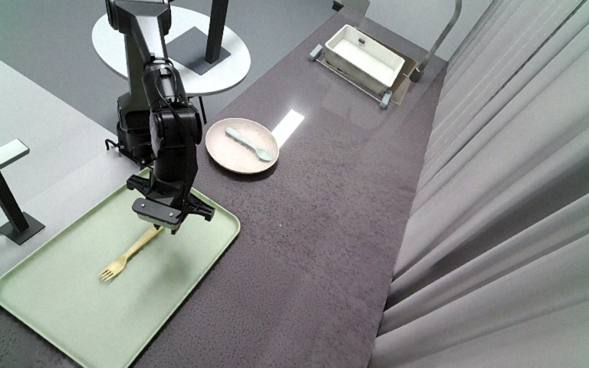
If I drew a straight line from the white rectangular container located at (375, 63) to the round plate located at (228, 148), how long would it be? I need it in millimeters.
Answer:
around 879 mm
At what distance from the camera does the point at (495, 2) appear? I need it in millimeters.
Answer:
around 1449 mm
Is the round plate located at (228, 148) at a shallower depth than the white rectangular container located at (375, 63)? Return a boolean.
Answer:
true
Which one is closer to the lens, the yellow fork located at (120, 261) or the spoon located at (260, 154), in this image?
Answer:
the yellow fork
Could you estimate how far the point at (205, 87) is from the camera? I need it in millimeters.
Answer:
around 1230 mm
